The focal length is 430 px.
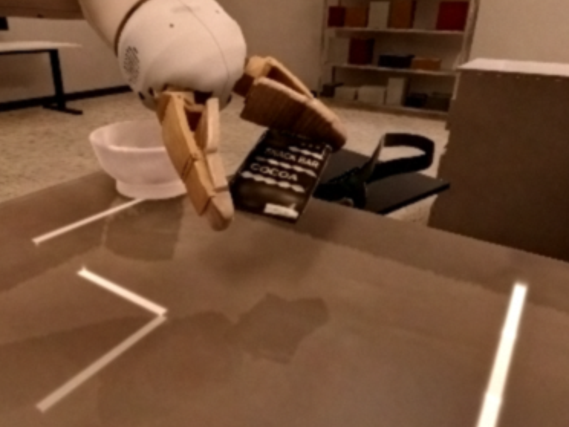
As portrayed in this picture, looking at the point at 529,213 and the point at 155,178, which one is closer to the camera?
the point at 155,178

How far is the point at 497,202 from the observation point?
77.05 inches

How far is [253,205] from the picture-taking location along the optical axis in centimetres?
28.9

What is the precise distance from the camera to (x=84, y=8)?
1.020 ft

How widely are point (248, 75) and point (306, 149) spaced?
0.241 ft

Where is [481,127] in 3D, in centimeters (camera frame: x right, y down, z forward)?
(83.2, -37.7, 187.8)

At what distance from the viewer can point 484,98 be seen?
1.832m

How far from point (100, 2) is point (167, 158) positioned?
150 millimetres

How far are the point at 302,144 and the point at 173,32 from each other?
0.412 ft

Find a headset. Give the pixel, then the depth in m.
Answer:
[349, 182], 0.568 m

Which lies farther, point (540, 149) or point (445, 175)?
point (445, 175)

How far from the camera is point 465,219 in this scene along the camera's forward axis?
6.734 feet

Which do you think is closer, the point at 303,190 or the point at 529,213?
the point at 303,190

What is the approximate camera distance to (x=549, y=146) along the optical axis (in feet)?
5.846

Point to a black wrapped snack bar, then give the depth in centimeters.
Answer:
(286, 158), 32.3 centimeters

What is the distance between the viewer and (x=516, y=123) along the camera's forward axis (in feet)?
5.934

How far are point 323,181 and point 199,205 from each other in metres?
0.795

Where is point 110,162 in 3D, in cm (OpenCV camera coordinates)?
(-17.2, -5.1, 41.2)

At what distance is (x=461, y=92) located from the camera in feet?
6.119
